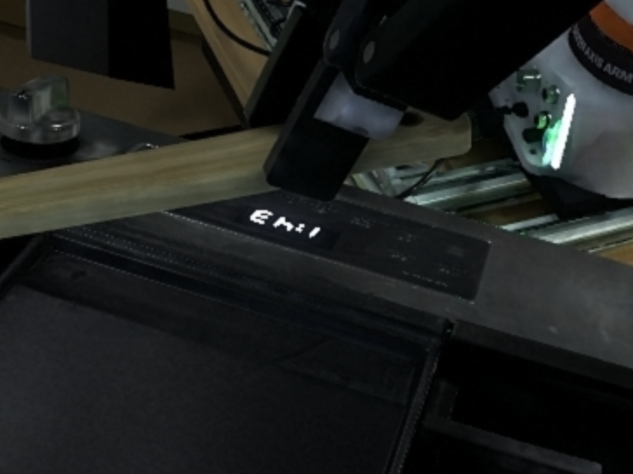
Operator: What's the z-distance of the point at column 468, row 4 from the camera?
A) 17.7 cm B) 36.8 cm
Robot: A
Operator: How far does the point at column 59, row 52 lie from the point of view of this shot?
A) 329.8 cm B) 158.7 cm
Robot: B
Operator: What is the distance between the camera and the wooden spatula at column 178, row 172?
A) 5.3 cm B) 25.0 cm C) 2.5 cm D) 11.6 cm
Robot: B
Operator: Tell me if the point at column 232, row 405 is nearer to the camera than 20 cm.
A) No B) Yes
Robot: A
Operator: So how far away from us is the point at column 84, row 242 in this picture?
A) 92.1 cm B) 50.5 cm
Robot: B
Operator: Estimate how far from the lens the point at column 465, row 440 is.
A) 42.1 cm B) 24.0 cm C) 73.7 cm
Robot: A
